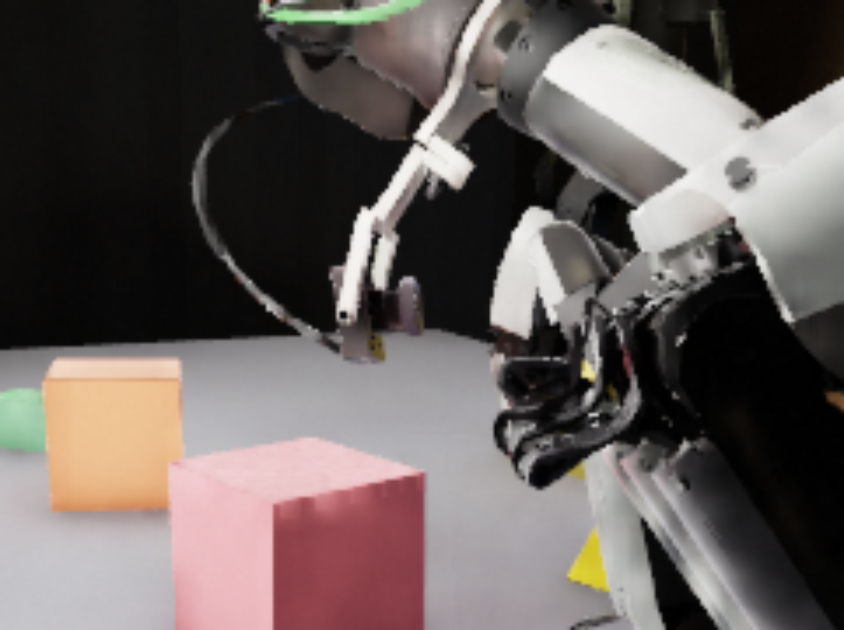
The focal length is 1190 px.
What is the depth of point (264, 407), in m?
0.759
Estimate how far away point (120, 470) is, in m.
0.529
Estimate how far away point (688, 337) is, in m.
0.150
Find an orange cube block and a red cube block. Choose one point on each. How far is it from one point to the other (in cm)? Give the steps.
Orange cube block: at (106, 456), depth: about 52.7 cm
Red cube block: at (253, 596), depth: about 34.8 cm
Gap across the image: about 8.7 cm
Depth gap = 52.7 - 34.8 = 17.9 cm
Straight-line distance = sqrt(gap across the image^2 + depth gap^2) = sqrt(8.7^2 + 17.9^2) = 19.9 cm
